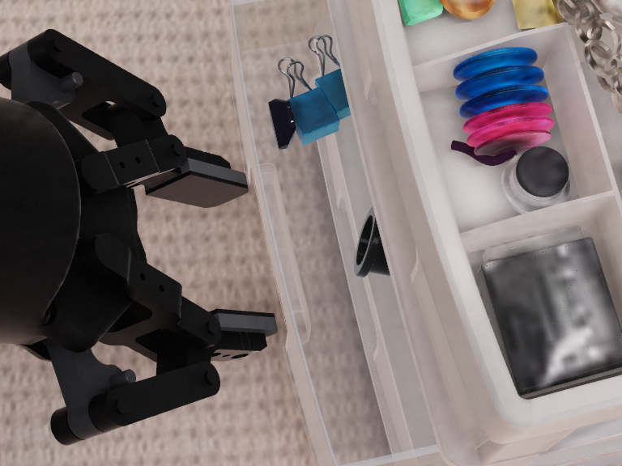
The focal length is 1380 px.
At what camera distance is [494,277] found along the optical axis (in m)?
0.43

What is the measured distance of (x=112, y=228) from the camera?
0.45 m

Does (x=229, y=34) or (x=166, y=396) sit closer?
(x=166, y=396)

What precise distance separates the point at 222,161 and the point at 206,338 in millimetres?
82

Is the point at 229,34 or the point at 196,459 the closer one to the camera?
the point at 196,459

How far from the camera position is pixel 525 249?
17.39 inches

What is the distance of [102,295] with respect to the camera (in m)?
0.44

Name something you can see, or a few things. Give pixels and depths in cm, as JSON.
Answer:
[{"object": "blue binder clip", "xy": [317, 108], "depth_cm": 57.7}]

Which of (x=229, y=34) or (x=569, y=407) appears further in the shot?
(x=229, y=34)

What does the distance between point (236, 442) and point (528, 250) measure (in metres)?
0.22

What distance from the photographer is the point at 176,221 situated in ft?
2.12

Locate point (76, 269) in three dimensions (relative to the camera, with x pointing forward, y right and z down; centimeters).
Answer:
(43.3, -7.3, 1.1)

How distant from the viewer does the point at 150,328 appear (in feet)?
1.52

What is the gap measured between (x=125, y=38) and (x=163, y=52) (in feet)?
0.06

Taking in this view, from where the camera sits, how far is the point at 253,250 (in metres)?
0.64

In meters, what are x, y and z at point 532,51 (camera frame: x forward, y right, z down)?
(0.443, 0.071, -0.059)

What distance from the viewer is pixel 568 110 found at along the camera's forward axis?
450 mm

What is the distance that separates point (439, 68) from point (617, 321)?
0.327 feet
